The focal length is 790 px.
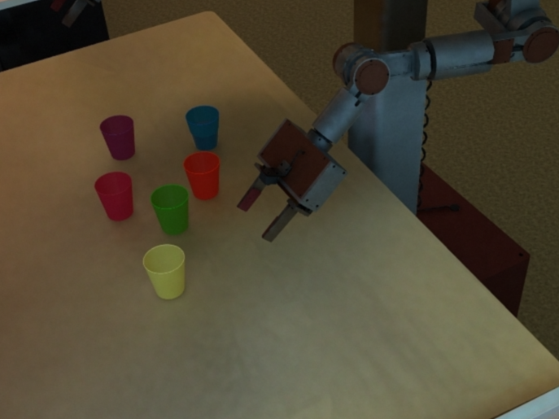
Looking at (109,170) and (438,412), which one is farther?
(109,170)

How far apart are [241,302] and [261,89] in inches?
28.46

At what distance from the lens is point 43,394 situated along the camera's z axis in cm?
133.7

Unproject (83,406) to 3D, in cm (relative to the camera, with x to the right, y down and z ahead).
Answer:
(-32.6, 32.7, 131.5)

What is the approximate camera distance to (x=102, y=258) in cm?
158.3

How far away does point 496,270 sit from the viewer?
208.3 centimetres

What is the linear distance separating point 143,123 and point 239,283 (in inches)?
23.86

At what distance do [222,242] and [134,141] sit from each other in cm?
42.5

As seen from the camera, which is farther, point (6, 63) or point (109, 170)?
point (6, 63)

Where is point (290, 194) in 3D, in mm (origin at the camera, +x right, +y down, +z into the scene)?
(17, -25, 1277)

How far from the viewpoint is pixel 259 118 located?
1.92m

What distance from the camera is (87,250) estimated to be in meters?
1.60

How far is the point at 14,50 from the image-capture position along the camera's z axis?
263.9 centimetres

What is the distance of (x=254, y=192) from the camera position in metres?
1.35

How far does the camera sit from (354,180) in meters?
1.73

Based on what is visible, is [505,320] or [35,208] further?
[35,208]

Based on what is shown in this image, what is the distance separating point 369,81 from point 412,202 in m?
0.87
